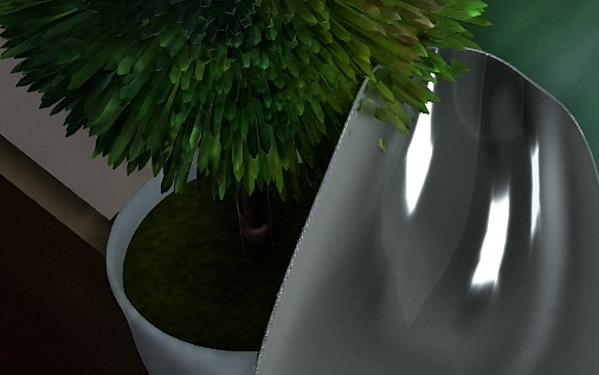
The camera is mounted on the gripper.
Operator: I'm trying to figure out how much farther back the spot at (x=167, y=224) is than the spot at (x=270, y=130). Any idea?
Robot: My estimate is 3.3 inches.
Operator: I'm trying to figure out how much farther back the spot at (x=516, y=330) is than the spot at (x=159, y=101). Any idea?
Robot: My estimate is 2.1 inches.
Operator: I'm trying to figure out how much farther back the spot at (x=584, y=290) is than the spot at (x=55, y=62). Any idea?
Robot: My estimate is 1.5 inches.
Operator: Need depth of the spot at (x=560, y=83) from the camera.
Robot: 7.8 inches or so.
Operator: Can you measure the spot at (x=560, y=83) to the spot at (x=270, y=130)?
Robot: About 2.9 inches apart.
